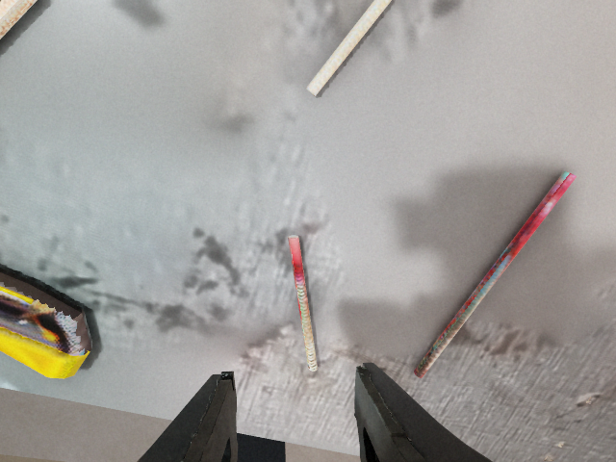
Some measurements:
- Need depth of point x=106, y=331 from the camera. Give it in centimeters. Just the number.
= 20.1
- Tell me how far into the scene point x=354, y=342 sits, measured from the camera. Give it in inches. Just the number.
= 8.5
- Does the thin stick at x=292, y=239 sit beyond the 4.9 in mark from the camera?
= yes
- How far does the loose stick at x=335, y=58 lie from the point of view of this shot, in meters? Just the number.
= 0.153
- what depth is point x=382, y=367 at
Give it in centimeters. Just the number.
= 22.3
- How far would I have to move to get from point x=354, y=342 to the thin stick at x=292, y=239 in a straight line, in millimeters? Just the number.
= 73
